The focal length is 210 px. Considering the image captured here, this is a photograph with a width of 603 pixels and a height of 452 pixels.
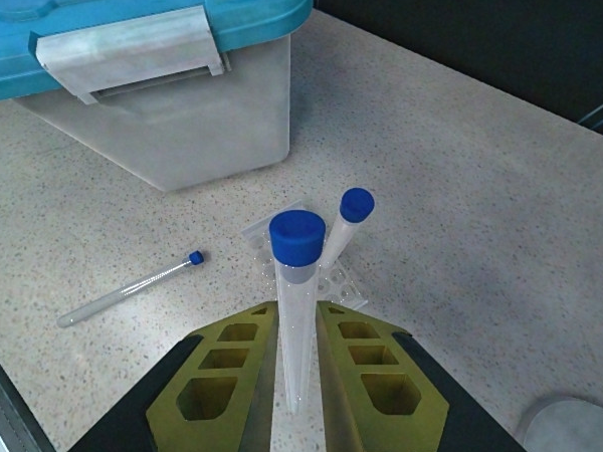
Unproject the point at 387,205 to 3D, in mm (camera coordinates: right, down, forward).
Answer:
(114, -28, 282)

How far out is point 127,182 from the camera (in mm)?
302

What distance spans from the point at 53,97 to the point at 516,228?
46.6 cm

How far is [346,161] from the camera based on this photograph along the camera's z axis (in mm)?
307

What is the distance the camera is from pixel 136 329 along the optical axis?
0.235 m

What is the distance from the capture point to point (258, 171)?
30.4 cm

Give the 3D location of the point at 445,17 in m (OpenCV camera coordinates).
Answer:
(0.224, -0.325, 0.336)

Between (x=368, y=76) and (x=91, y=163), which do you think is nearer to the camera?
(x=91, y=163)

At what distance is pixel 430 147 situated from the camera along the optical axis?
31.3 cm

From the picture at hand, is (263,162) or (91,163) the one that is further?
(91,163)

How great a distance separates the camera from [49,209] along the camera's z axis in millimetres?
290

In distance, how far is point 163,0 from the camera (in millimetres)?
140

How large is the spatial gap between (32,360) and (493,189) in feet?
1.920

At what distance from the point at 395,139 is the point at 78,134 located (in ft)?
1.173

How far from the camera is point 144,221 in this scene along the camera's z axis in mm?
281

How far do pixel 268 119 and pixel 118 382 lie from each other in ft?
1.033

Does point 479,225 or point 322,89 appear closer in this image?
point 479,225
